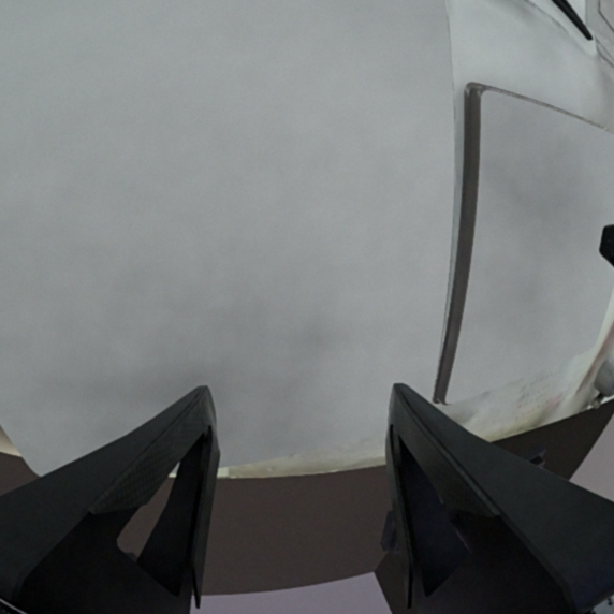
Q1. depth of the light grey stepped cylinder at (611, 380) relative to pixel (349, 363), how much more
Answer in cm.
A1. 15.8

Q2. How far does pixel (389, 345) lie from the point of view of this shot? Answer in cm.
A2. 13.6

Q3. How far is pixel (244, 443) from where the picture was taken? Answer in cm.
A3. 14.1

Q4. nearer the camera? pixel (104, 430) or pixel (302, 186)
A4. pixel (302, 186)

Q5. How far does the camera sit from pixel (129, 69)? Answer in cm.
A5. 7.4

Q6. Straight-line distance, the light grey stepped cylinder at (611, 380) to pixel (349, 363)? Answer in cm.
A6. 39.3

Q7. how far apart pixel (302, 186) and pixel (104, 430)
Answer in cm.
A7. 12.6

